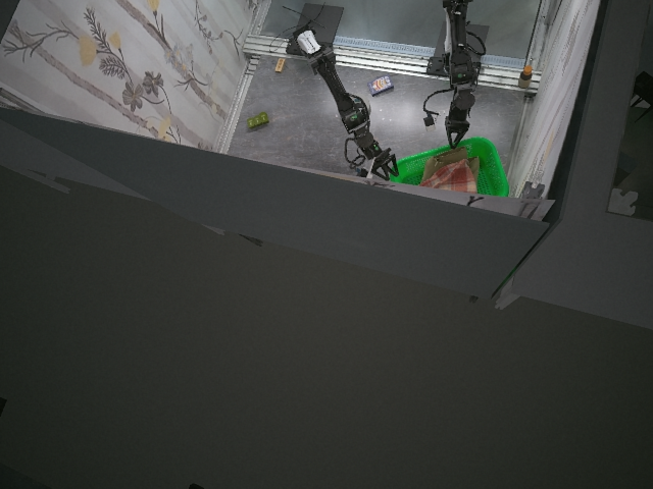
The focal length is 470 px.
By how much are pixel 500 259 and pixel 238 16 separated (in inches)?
63.05

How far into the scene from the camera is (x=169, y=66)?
5.546 feet

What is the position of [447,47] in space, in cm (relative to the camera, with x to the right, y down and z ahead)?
(42.9, -70.0, 167.7)

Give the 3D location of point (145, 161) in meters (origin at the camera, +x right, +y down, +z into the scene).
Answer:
(-0.443, -0.203, 1.156)

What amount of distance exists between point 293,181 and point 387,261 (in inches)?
27.45

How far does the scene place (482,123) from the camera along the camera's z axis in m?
1.789

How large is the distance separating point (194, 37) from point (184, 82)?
0.175 metres

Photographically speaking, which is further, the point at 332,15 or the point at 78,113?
the point at 332,15

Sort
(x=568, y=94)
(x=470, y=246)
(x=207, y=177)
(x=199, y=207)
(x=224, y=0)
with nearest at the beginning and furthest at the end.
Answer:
(x=568, y=94)
(x=470, y=246)
(x=207, y=177)
(x=199, y=207)
(x=224, y=0)

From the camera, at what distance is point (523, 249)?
91.4 cm

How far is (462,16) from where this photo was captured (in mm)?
1471

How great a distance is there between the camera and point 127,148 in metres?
1.076

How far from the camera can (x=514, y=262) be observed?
3.417 ft

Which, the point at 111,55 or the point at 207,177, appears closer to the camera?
the point at 207,177

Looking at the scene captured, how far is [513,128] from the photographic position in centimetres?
175.7

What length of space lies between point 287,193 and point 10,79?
764 millimetres

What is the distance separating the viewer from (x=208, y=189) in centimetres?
127.0
